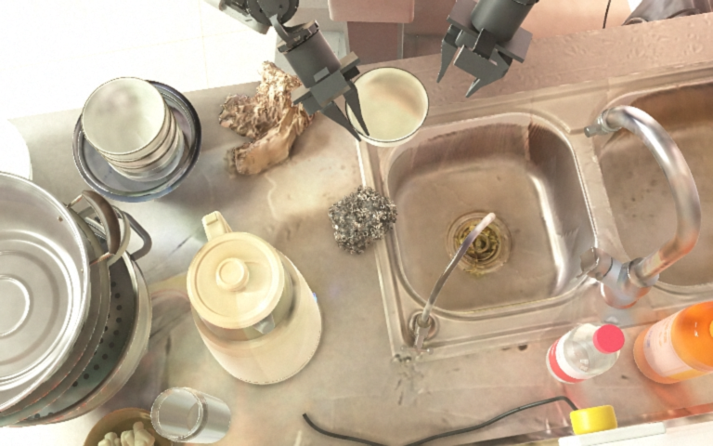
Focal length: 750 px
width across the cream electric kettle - 14.3 centimeters
